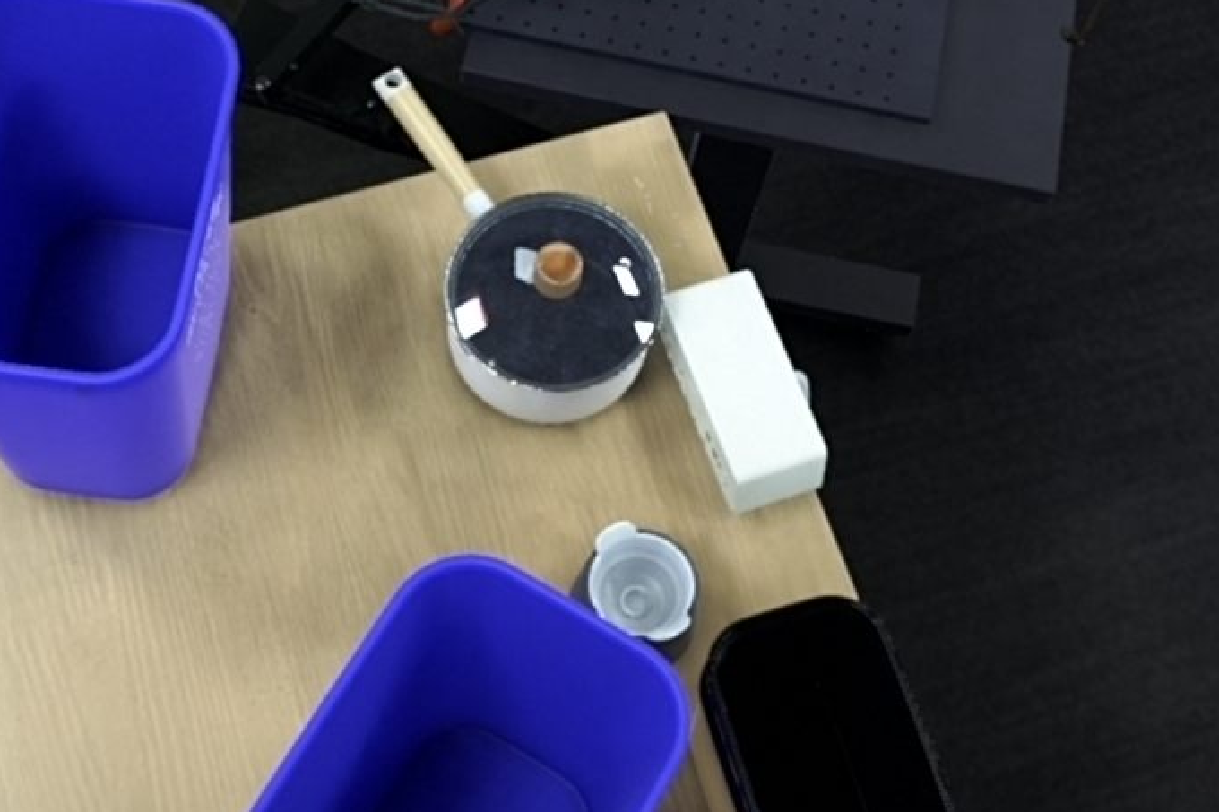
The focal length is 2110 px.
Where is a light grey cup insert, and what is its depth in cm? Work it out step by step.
Position in the image: (642, 576)
Endpoints: (595, 561), (688, 607)
Apparent size = sqrt((688 - 595)^2 + (607 - 561)^2) = 104 px
Physical size: about 7.6 cm
Distance = focal length * physical size / apparent size = 2110 * 7.6 / 104 = 154.2 cm
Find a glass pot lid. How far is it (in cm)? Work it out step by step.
Position in the image: (549, 257)
Endpoints: (442, 292), (664, 292)
Apparent size = 664 - 442 = 222 px
Physical size: about 17.1 cm
Distance = focal length * physical size / apparent size = 2110 * 17.1 / 222 = 162.5 cm
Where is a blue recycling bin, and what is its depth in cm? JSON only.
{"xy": [58, 164], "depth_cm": 161.5}
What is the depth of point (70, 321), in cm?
165.6
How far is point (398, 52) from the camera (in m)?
2.639
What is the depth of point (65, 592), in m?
1.567
